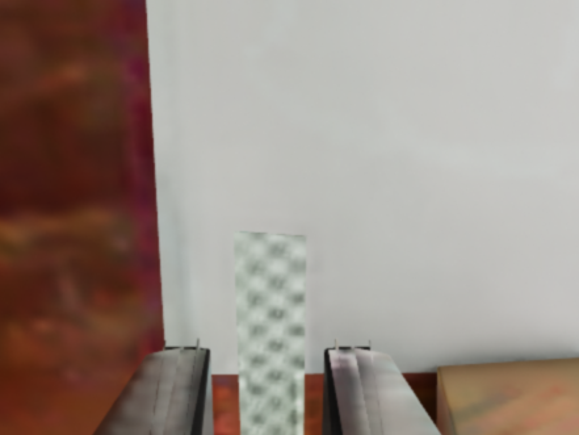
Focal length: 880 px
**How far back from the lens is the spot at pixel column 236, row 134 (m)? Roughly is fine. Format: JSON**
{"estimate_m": 0.15}

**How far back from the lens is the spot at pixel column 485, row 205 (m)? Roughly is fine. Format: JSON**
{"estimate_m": 0.16}

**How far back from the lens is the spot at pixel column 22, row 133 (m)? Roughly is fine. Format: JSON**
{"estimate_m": 0.15}

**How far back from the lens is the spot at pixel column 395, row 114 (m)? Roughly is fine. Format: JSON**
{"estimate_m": 0.15}

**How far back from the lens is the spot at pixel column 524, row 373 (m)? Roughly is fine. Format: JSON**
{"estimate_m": 0.17}

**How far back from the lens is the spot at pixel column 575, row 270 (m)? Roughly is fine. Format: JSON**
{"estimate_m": 0.16}

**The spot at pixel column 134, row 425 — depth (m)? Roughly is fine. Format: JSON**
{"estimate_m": 0.11}

